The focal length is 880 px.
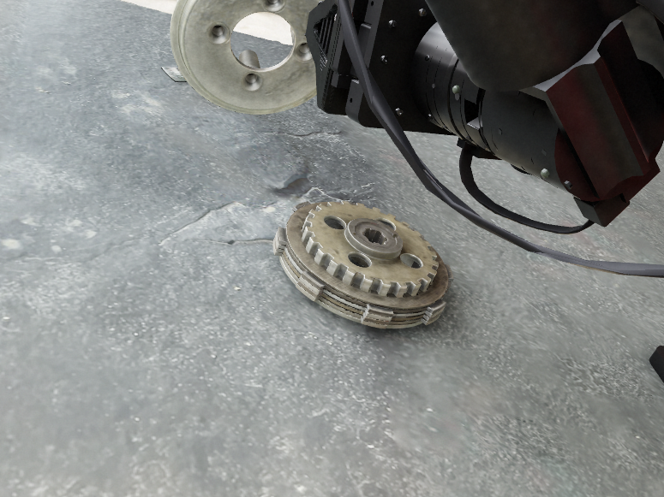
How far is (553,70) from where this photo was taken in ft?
1.045

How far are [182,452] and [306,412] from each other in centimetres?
7.5

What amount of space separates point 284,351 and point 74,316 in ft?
0.375

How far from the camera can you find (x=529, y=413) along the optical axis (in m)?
0.517

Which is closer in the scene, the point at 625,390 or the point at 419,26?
the point at 419,26

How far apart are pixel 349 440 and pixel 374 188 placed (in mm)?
276

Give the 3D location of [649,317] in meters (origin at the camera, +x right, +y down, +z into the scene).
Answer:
(0.234, 0.051, 0.660)

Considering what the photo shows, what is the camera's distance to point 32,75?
647 millimetres

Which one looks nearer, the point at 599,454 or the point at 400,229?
the point at 599,454

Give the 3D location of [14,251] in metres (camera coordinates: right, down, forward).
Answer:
(-0.174, 0.002, 0.479)

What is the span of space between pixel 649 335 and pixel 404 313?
0.698ft

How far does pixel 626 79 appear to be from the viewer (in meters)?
0.333

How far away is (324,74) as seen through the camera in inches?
17.02

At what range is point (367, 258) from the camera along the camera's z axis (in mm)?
547

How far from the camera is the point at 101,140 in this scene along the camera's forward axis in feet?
1.984

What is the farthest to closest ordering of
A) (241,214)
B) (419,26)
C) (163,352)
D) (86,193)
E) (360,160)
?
(360,160), (241,214), (86,193), (163,352), (419,26)

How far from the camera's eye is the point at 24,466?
14.51 inches
